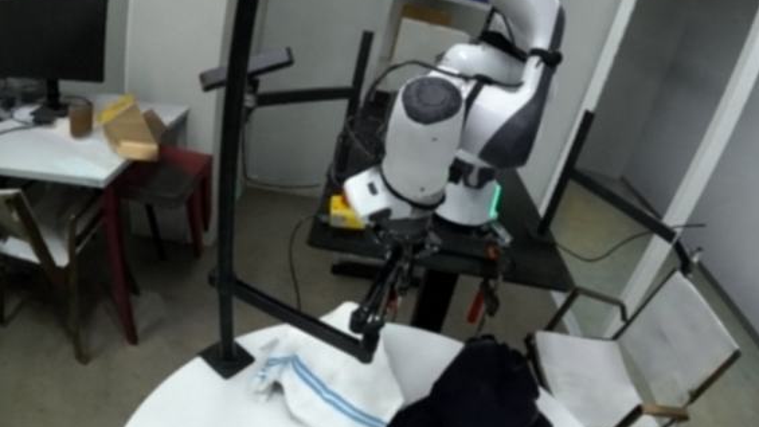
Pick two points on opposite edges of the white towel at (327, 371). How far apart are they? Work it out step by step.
Real size ≈ 26.4 cm
Endpoints: (264, 345), (402, 404)
Size in the image = √((402 - 264)² + (404 - 345)²) = 150 px
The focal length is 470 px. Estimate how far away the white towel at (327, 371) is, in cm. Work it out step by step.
Distance = focal length · real size / size in the image = 470 · 26.4 / 150 = 82.7 cm
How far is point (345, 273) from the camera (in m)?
2.19
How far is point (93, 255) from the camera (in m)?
1.80
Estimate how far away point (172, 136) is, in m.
1.74
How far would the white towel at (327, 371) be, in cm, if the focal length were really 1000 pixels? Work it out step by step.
Distance = focal length · real size / size in the image = 1000 · 26.4 / 150 = 176.0 cm
